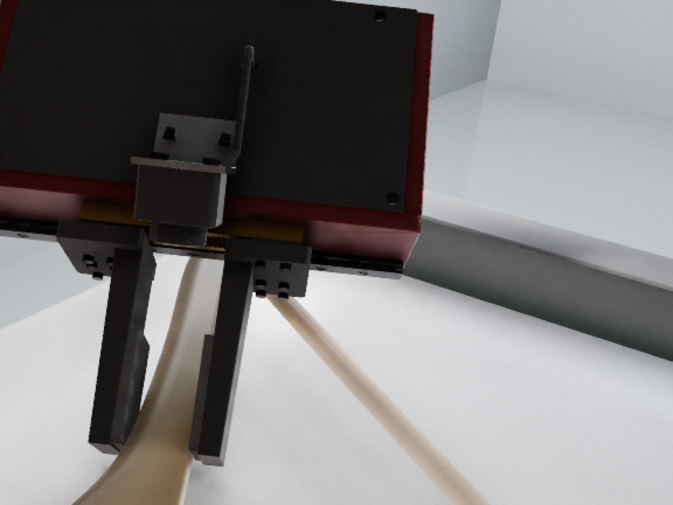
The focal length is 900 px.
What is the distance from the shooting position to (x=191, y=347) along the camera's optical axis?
1.055 feet

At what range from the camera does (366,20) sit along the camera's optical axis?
1.028ft

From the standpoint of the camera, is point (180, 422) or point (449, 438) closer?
point (180, 422)

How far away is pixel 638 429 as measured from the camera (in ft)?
1.164

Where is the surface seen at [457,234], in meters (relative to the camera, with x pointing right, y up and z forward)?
(0.060, 0.009, 0.456)

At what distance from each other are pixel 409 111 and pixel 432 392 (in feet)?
0.390

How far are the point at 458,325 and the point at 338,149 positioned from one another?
0.151 m

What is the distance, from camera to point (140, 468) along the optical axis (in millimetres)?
260

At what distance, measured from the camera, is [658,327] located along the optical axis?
1.380 feet

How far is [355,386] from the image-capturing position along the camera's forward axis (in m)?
0.320

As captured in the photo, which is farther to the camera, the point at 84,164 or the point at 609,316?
the point at 609,316

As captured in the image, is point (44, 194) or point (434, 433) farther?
point (434, 433)

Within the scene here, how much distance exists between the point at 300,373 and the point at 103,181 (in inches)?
4.72

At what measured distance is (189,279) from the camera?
1.214ft

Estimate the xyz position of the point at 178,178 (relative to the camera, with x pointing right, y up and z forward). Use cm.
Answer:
(-4.5, 2.1, 25.6)

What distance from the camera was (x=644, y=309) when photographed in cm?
42.1

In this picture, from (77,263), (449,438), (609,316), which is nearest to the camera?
(77,263)

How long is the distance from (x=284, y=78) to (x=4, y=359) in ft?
0.505

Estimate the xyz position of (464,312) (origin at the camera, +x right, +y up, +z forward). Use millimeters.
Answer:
(61, -29, 433)

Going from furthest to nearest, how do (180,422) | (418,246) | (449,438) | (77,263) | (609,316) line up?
1. (418,246)
2. (609,316)
3. (449,438)
4. (77,263)
5. (180,422)

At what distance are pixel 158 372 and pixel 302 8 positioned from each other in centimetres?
13.5

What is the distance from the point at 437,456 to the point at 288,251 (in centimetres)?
7.9

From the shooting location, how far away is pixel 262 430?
321mm
